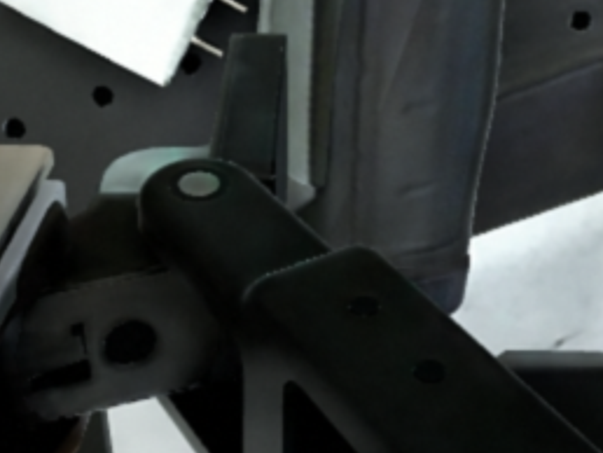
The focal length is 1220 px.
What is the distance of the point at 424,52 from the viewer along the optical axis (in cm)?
27.8

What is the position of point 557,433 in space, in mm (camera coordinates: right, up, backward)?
(17, -14, -83)

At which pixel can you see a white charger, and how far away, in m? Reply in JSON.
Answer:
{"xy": [146, 22], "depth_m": 0.297}

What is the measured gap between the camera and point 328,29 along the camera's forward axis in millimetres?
279

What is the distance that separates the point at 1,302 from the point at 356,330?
0.031 m

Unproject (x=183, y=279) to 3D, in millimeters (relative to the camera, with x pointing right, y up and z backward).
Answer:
(-11, -5, -112)

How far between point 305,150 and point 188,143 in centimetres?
5.0

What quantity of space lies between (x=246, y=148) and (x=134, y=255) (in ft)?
0.063

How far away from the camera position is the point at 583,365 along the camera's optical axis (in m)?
0.100

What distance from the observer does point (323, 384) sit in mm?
91

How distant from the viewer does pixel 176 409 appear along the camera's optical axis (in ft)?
0.410

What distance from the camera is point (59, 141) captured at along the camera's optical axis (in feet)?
1.075

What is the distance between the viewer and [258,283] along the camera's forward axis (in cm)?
9.9

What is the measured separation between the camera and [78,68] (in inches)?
12.71
